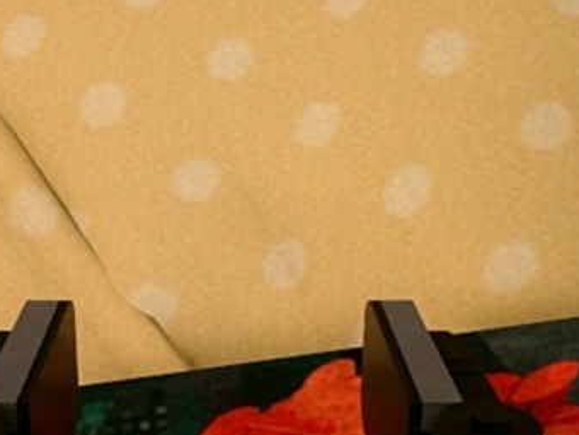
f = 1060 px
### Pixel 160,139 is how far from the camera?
25.0 centimetres.

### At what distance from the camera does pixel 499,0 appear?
The depth is 24.7 centimetres.

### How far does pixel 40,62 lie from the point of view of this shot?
The depth is 25.9 centimetres.

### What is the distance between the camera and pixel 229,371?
Close to 21.5 centimetres.

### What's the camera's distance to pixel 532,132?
Somewhere near 23.6 centimetres.

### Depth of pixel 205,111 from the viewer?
25.2 centimetres from the camera.

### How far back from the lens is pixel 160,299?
I'd say 23.4 centimetres.

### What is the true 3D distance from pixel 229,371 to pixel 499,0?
The distance is about 10.6 centimetres.

